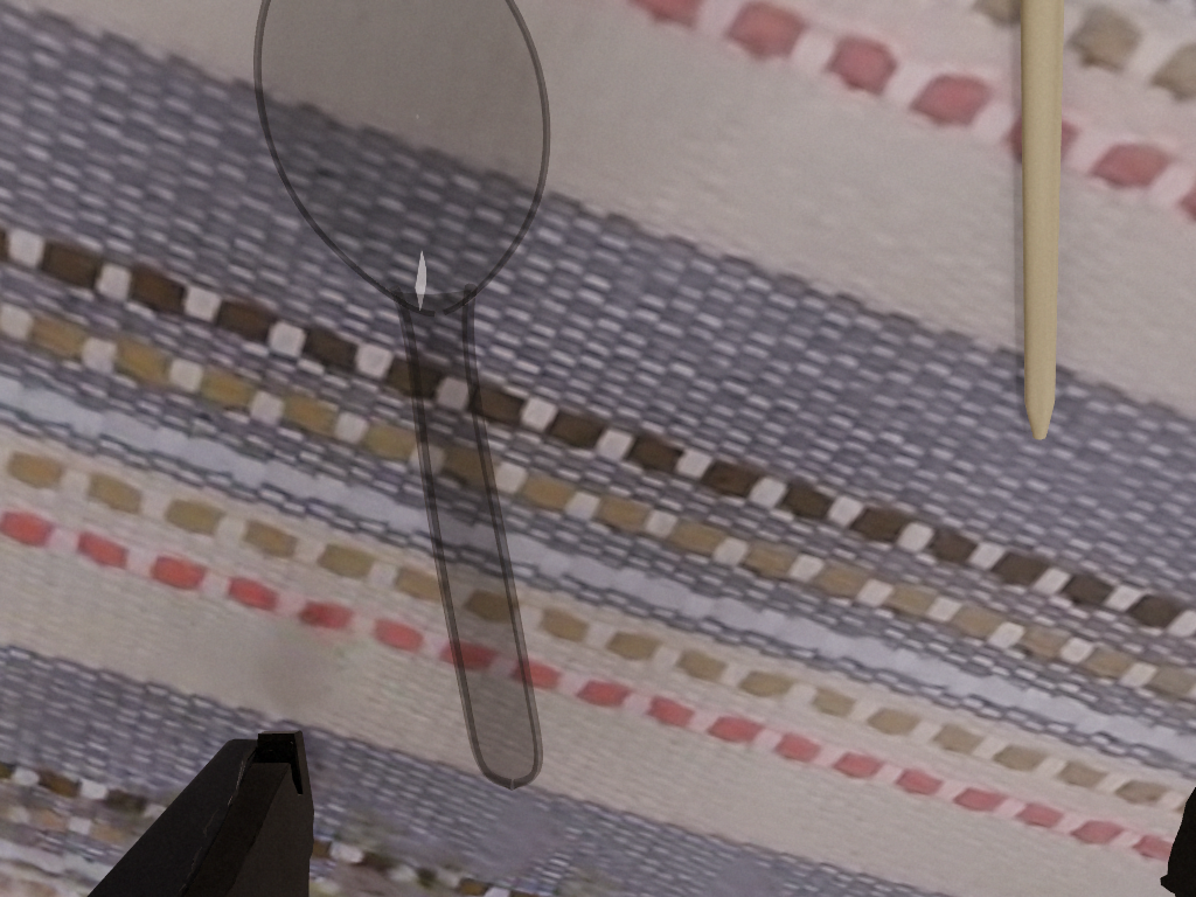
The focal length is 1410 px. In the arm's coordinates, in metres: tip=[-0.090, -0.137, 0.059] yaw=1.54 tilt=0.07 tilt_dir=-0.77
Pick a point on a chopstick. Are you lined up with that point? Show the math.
Chopstick: pixel (1040, 247)
Spot straight below the gripper: (717, 100)
Offset right in the picture ≈ 0.046 m
Offset up in the picture ≈ -0.019 m
Picture right, in the arm's axes = (cos(yaw), sin(yaw)) = (cos(1.54), sin(1.54)) = (0.031, 1.000)
Picture up, in the arm's axes = (-sin(yaw), cos(yaw)) = (-1.000, 0.031)
Move = offset right * picture right + offset up * picture up = 0.046 * (0.031, 1.000) + (-0.019) * (-1.000, 0.031) = (0.020, 0.045) m
New position = tip + move = (-0.090, -0.137) + (0.020, 0.045) = (-0.070, -0.092) m
Length of the move = sqrt(0.020^2 + 0.045^2) = 0.049 m
Lined up (within 0.02 m)? 0.049 >= 0.02, so no
